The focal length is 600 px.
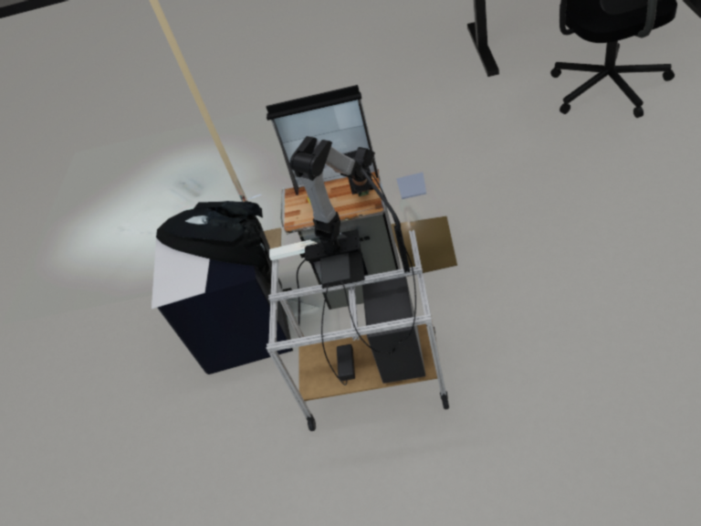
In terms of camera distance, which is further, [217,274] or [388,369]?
[217,274]

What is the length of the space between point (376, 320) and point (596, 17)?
6.667 feet

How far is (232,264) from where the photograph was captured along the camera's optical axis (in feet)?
7.619

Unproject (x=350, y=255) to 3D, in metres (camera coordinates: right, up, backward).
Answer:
(-0.002, 0.027, -2.111)

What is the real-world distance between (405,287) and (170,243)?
40.35 inches

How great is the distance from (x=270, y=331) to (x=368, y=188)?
658mm

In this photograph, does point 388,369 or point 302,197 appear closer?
point 388,369

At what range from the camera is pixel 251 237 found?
2338mm

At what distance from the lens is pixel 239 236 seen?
2344mm

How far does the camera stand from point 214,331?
7.907 feet

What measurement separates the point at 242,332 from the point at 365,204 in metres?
0.732

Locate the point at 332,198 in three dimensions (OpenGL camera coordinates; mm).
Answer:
(-71, 256, -2373)

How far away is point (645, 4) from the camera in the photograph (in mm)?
2762

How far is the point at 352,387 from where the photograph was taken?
7.228ft

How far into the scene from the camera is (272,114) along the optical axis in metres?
2.198

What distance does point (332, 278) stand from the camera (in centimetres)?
205.1
